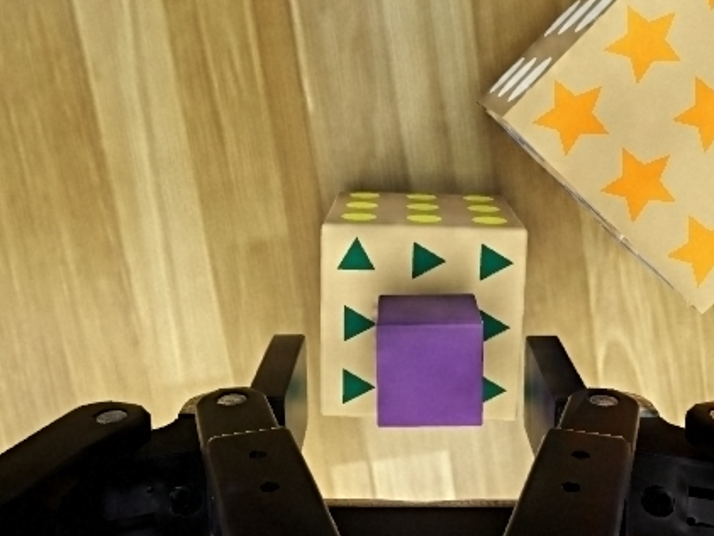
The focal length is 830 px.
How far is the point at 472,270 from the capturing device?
0.707ft

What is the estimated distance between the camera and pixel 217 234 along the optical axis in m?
0.273

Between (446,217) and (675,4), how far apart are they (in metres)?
0.079

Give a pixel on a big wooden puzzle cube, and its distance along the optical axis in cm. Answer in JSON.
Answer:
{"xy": [662, 141], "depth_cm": 18.9}

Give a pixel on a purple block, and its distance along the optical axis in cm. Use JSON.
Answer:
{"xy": [441, 328], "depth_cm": 19.3}

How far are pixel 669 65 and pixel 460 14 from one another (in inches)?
3.29

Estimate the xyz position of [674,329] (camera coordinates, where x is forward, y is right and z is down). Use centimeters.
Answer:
(27.2, 10.5, 2.1)

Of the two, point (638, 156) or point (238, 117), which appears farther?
point (238, 117)

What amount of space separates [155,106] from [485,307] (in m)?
0.124

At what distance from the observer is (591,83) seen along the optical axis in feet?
0.613

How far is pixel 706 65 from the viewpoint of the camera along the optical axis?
0.605 ft

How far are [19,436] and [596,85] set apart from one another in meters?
0.224

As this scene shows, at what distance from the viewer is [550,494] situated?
0.101m

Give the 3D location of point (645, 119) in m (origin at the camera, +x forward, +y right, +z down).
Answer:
(0.188, 0.067, -0.034)

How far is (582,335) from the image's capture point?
0.274 meters

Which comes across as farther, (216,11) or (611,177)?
(216,11)

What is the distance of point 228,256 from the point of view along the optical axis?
0.901ft

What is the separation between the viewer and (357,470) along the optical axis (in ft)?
0.954

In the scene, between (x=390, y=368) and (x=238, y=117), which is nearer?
(x=390, y=368)
